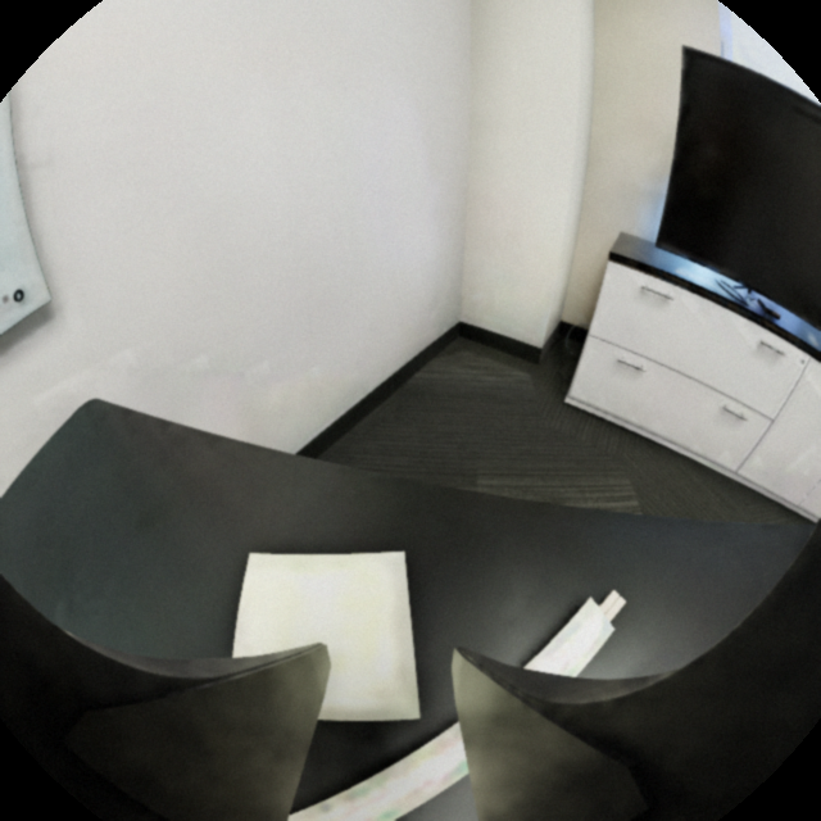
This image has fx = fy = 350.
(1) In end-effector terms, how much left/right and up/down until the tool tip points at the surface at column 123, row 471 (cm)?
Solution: The offset is 20.5cm left and 0.8cm up.
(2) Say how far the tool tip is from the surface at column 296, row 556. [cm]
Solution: roughly 8.0cm
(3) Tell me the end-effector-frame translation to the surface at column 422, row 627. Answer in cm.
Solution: Go 1.2cm right, 3.0cm down and 4.1cm forward.
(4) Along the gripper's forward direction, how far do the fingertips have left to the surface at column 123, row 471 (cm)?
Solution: Approx. 11.2cm.
